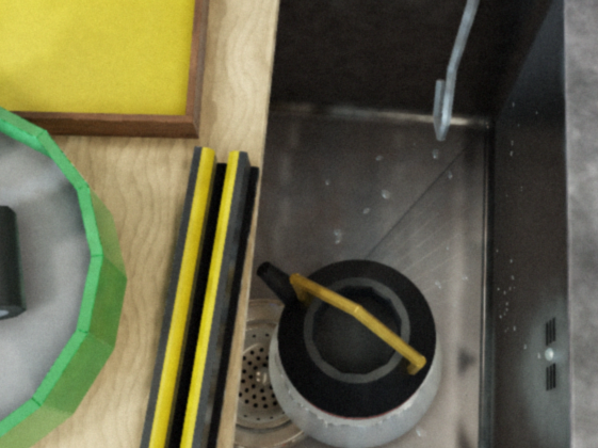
Set the gripper width for the kettle: how wide is it?
A. 6.1 centimeters
B. 9.8 centimeters

B

If you stretched a string from the hook located at (470, 14) straight to the kettle located at (353, 307), how long would it be?
A. 7.5 centimeters
B. 3.5 centimeters
C. 15.9 centimeters
D. 33.8 centimeters

C

How far does the kettle lie from the point of view of this shot?
A. 78.9 centimeters
B. 149.8 centimeters
C. 41.5 centimeters
D. 21.9 centimeters

C

